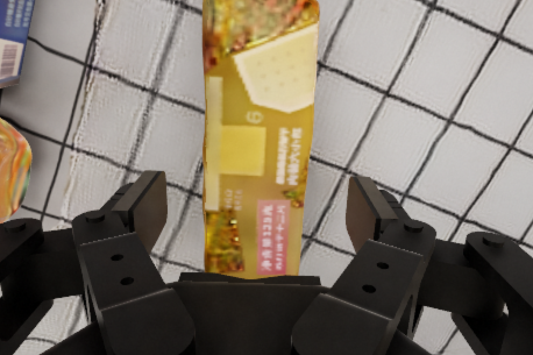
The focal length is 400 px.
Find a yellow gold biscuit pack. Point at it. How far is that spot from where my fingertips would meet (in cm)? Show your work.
Where the fingertips would meet: pixel (256, 196), depth ≈ 15.5 cm
Yellow gold biscuit pack: pixel (267, 44), depth ≈ 15.4 cm
Forward = object depth − fingertip depth = 15.4 − 15.5 = -0.1 cm
Right of the fingertips ≈ 0.4 cm
Down from the fingertips ≈ -5.8 cm
Straight-line distance = √(forward² + right² + down²) = √((-0.1)² + 0.4² + (-5.8)²) = 5.8 cm
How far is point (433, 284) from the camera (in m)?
0.104
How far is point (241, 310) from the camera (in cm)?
7.7
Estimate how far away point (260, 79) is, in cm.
15.8
